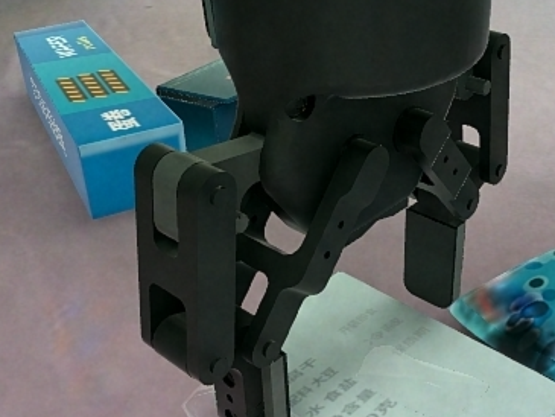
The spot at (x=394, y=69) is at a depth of 18.3 cm.
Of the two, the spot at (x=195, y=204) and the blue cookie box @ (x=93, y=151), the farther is the blue cookie box @ (x=93, y=151).
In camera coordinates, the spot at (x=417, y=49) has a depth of 18.2 cm.
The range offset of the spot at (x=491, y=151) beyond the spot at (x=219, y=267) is 8.3 cm.
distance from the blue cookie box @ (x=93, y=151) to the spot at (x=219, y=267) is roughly 22.4 cm
